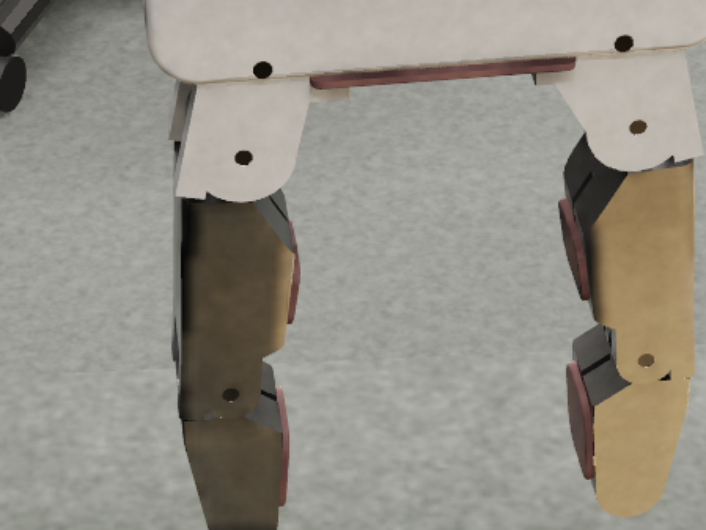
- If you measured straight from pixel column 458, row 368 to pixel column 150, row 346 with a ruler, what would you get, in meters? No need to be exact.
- 0.3m.
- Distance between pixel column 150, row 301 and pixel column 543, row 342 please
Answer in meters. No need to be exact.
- 0.3m.
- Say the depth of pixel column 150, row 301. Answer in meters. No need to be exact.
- 2.3m.
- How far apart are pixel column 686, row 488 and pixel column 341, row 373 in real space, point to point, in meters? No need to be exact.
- 0.3m.
